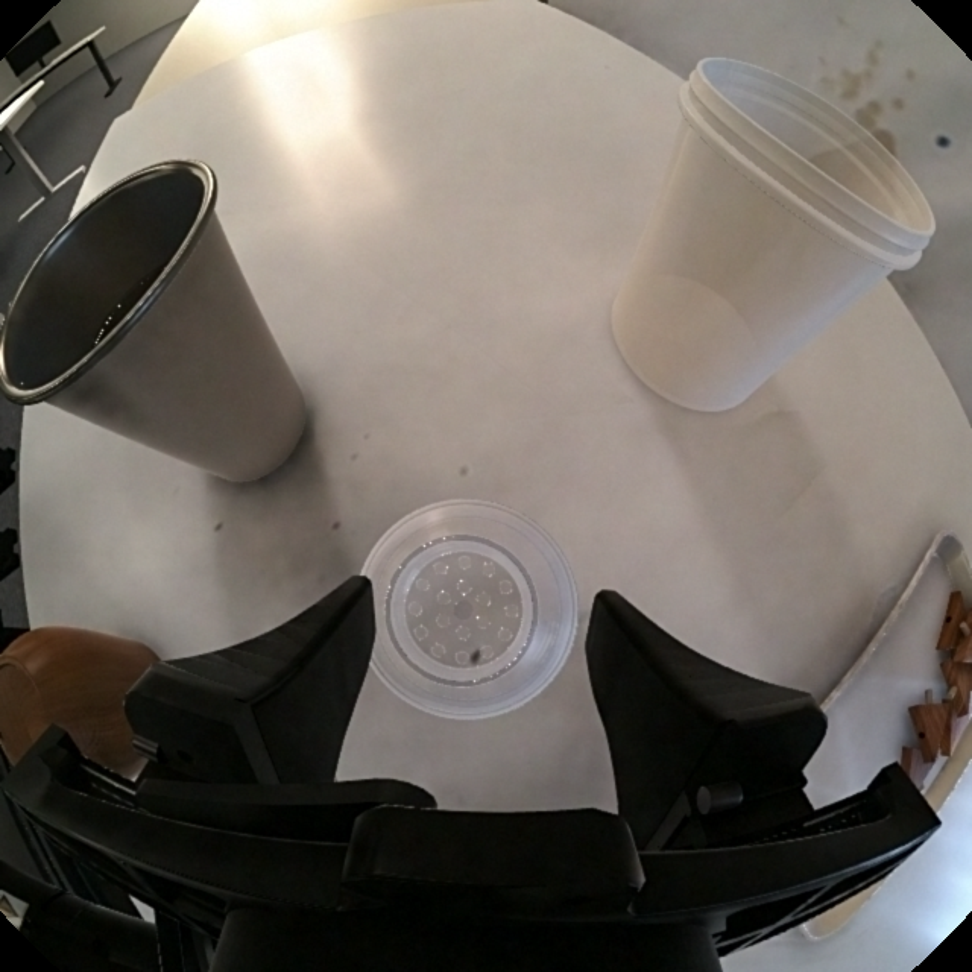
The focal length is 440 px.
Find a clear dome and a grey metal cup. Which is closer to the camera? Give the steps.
Clear dome: at (524, 676), depth ≈ 12.7 cm
Grey metal cup: at (179, 375), depth ≈ 10.2 cm
Compare the depths: 10.2 < 12.7
Closer: grey metal cup
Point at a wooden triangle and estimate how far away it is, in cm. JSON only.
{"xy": [924, 728], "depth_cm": 14.2}
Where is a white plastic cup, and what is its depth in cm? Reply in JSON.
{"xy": [813, 199], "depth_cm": 7.8}
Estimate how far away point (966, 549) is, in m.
0.188
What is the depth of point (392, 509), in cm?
19.0
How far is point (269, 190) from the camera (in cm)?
25.1
